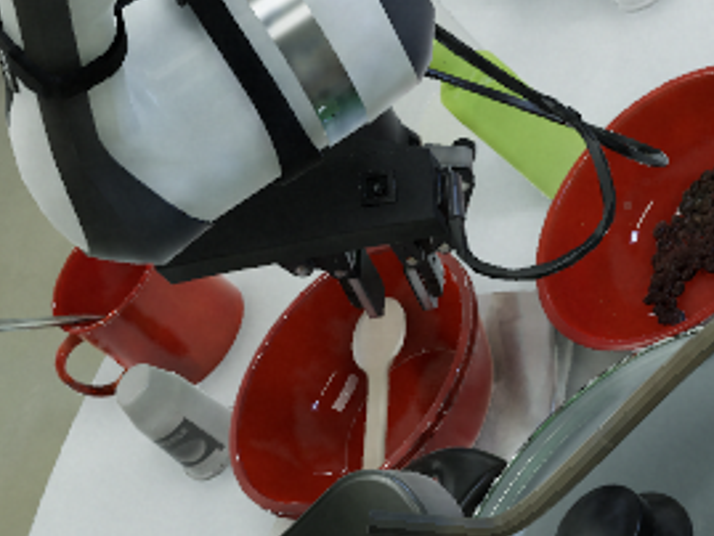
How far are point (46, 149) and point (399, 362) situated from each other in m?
0.455

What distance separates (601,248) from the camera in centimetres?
148.7

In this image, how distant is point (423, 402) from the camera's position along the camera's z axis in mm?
1543

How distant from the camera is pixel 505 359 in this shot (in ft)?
4.998

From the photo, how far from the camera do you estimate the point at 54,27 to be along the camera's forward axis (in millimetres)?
1059

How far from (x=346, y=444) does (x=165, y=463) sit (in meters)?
0.163

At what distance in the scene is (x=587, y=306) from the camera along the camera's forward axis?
4.790 feet

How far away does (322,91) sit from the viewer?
3.846ft

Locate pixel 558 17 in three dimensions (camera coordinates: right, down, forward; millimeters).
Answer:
(115, -143, 1668)

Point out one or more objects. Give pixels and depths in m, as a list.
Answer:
- red bowl [452, 425]: 1.464 m
- wooden spoon [375, 343]: 1.557 m
- small grey bottle [168, 399]: 1.622 m

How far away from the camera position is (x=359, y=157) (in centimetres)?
128.4

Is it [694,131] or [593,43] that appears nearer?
[694,131]

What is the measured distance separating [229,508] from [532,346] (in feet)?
0.721

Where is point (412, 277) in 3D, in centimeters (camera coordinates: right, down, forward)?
(2.7, 0.5, 144.2)

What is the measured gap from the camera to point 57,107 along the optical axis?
1.106m

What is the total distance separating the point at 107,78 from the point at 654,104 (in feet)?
1.488

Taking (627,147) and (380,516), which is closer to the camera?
(380,516)

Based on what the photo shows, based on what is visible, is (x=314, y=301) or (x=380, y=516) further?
(x=314, y=301)
